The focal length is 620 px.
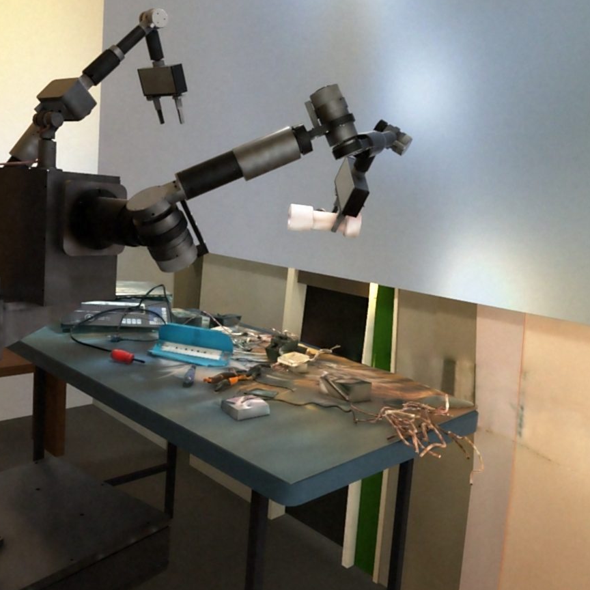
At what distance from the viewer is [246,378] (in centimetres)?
146.9

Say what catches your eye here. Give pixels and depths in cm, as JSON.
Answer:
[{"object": "white dumbbell-shaped cylinder", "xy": [318, 220], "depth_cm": 166.4}, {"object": "blue lamp casing", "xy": [199, 348], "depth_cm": 166.6}, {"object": "flat box", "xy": [253, 405], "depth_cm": 125.3}, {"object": "black electrical block", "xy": [283, 347], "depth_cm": 166.8}]

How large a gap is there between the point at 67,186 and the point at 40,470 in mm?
888

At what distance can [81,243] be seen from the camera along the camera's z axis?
4.208ft

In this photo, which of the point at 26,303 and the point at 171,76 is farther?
the point at 171,76

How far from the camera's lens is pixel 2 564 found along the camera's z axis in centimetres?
130.3

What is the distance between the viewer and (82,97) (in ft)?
4.564

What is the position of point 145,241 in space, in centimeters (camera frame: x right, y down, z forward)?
(-28.2, -10.1, 117.2)

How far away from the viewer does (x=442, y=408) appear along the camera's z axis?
129.0cm

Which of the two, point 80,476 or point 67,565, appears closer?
point 67,565

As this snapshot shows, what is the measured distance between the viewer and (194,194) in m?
1.155

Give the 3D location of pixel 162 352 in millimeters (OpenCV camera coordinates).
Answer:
(-354, 153, 1664)

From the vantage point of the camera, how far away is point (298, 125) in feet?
3.807

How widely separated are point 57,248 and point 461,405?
942 millimetres

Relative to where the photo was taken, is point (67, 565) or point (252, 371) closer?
point (67, 565)

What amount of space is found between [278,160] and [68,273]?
1.716ft

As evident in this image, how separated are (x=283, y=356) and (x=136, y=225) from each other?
620 millimetres

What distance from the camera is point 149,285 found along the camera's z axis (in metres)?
2.095
